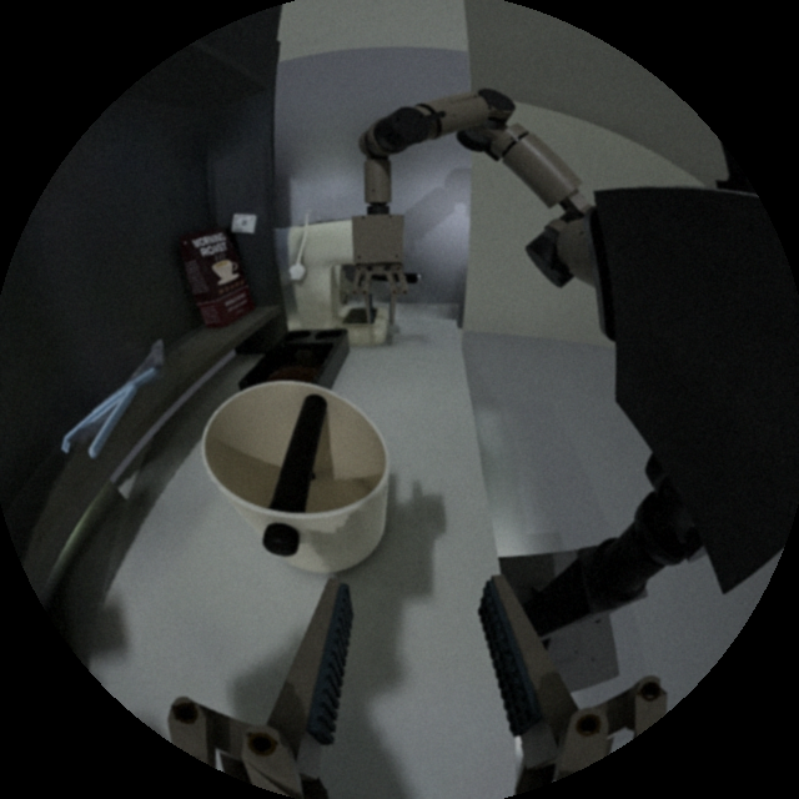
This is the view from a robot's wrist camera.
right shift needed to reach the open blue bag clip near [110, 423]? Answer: No.
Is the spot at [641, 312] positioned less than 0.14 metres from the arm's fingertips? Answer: No.
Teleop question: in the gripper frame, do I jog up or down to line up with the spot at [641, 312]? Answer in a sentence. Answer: It's up.
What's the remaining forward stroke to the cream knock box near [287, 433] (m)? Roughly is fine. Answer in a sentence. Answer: I'd say 0.21 metres.
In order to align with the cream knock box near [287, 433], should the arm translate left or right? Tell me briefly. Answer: Left, I think.
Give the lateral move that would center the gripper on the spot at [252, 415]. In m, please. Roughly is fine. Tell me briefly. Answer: Around 0.15 metres to the left.
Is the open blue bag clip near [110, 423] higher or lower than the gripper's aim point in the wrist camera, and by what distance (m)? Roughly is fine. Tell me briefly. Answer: Should be 0.02 metres up.
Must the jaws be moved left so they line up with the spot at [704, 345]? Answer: No.
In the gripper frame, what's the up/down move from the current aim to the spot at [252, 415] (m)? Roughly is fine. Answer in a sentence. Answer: The spot at [252, 415] is 0.03 metres up.
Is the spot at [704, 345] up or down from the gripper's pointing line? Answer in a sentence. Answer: Shift up.
